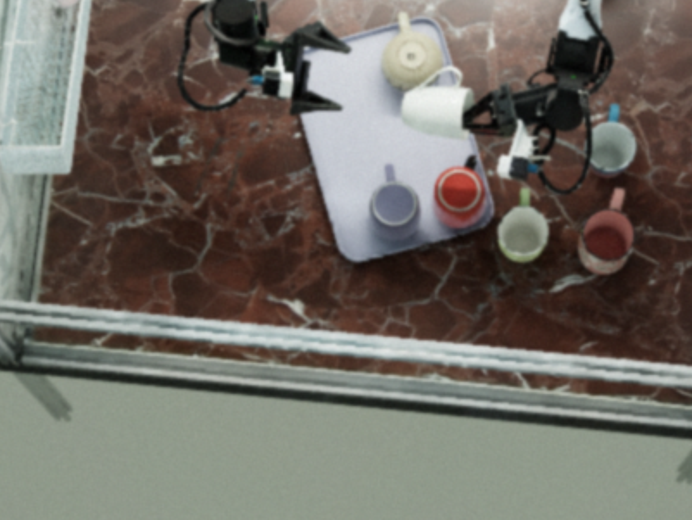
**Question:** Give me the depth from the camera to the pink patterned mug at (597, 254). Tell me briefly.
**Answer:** About 14.4 feet from the camera.

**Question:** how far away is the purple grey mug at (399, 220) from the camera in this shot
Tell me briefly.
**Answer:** Around 14.2 feet.

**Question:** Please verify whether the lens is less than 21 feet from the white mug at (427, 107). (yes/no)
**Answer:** yes

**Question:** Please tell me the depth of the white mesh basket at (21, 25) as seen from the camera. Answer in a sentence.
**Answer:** Its depth is about 13.8 feet.

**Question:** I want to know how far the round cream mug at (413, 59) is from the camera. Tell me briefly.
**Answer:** About 14.3 feet from the camera.

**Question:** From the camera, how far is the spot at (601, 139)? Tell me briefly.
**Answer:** Maybe 14.4 feet.

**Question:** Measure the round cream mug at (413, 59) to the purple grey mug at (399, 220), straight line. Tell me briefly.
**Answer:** Close to 0.9 feet.

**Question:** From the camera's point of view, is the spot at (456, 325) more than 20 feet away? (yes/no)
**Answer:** no

